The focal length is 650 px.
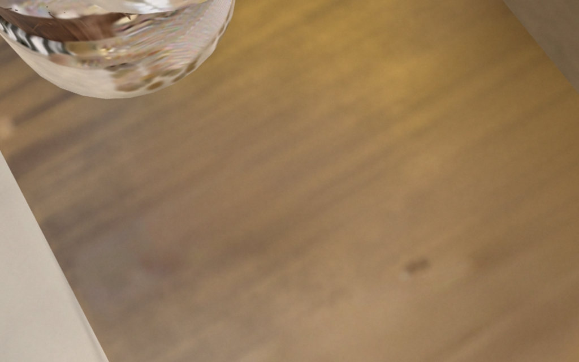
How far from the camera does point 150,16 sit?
0.195m

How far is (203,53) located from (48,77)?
5.5cm

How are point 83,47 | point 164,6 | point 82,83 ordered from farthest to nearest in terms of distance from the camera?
point 82,83, point 83,47, point 164,6

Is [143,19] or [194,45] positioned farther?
[194,45]

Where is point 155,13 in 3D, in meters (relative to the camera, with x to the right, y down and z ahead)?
(-0.040, -0.050, 0.196)

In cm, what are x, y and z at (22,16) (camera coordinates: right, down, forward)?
(-7.5, -4.6, 18.4)

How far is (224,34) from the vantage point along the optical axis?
0.790ft

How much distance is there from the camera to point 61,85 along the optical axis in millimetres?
232

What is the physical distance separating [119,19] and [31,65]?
2.22 inches

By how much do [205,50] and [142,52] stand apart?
30 mm

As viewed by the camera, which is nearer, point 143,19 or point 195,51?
point 143,19

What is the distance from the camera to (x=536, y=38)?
24.0 centimetres

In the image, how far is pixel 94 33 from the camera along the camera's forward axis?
0.635ft

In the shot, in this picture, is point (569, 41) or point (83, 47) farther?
point (569, 41)

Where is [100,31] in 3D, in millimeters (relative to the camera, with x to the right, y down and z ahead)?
(-56, -44, 193)

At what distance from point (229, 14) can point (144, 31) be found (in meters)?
0.046

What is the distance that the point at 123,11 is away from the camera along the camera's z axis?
0.585ft

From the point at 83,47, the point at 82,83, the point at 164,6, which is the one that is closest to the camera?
the point at 164,6

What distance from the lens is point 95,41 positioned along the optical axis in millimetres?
199

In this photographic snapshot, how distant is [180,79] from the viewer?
0.237 m

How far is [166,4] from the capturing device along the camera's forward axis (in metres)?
0.176

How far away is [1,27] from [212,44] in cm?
6.9
